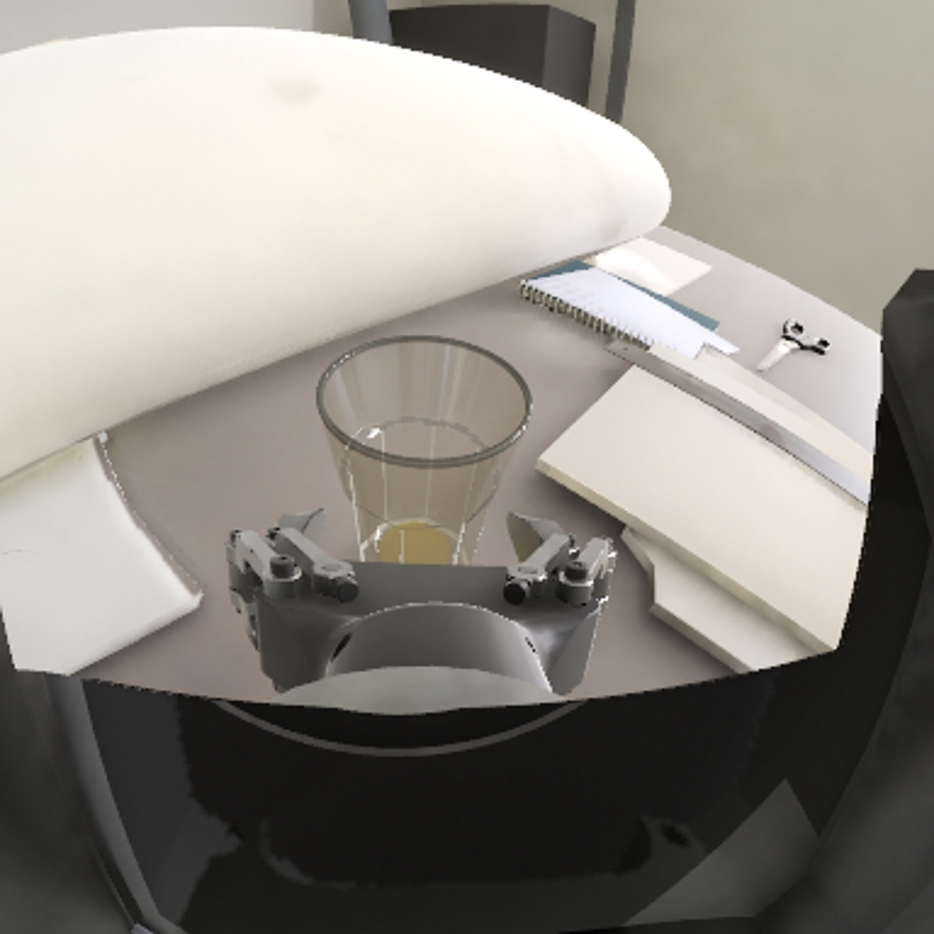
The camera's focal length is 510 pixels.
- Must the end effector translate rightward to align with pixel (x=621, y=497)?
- Yes
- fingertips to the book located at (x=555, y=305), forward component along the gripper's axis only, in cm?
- 29.7 centimeters
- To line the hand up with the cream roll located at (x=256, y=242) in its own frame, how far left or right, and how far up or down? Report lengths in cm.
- 9.7 centimeters to the left / 15.0 centimeters up
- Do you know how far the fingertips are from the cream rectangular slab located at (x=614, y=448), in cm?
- 16.7 centimeters
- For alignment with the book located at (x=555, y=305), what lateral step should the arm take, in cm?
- 15.8 centimeters to the right
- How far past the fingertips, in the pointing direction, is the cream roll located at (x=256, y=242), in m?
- 0.072 meters
